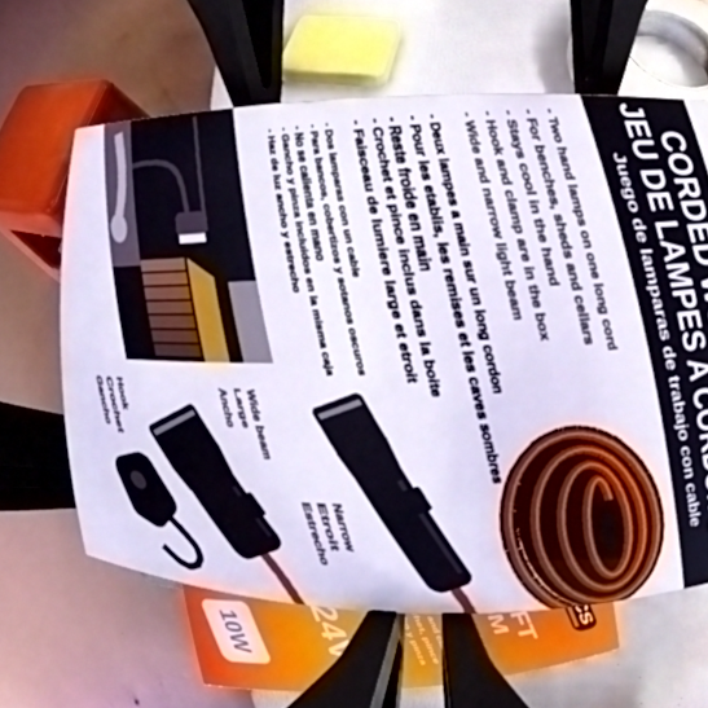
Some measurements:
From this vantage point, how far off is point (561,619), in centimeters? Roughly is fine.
16 centimeters.
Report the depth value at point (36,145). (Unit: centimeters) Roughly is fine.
73 centimeters.
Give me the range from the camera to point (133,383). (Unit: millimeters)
102 millimeters.
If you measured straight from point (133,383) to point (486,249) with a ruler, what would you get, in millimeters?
76 millimeters.
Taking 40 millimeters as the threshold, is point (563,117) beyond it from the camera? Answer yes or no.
Yes.
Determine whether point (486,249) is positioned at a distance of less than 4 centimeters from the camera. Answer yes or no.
No.
